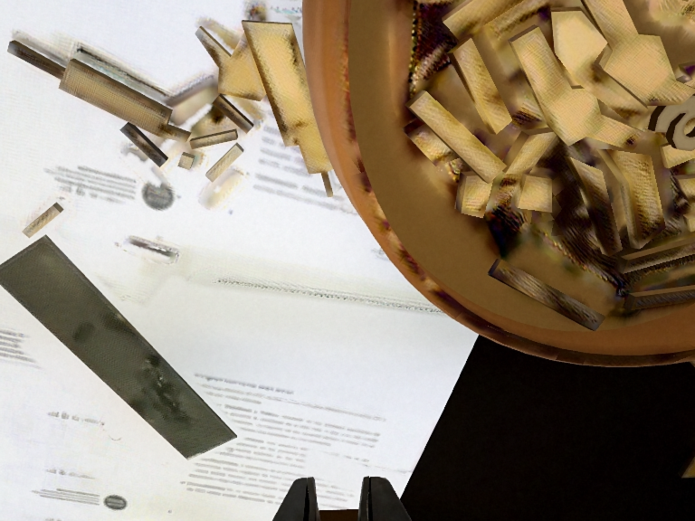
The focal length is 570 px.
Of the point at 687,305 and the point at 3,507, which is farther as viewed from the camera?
the point at 3,507

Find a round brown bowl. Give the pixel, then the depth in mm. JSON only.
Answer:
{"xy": [620, 350], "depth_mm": 145}

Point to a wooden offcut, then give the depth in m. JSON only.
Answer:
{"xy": [144, 113], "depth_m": 0.151}

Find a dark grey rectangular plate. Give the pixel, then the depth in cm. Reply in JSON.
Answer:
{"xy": [163, 406], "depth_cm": 20.4}

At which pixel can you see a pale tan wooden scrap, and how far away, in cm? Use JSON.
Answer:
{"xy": [630, 58], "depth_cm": 12.6}

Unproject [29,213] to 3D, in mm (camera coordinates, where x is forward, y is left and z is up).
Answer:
(167, 93, 14)

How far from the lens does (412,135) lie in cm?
12.6

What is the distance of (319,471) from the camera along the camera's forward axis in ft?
0.738

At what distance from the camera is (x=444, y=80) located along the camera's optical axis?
129mm

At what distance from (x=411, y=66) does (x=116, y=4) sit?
0.075m

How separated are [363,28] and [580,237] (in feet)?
0.259

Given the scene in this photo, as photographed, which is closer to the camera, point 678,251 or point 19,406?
point 678,251

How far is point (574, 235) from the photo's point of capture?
15.1cm

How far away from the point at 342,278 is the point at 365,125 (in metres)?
0.064

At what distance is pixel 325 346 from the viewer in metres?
0.195

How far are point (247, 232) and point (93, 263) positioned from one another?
0.049 metres

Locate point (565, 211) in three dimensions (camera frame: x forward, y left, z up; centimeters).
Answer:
(15.2, -5.8, 1.3)

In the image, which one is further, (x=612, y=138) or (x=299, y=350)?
(x=299, y=350)

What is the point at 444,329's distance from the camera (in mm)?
193

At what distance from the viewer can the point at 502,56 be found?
0.430 ft

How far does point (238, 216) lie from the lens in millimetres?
169
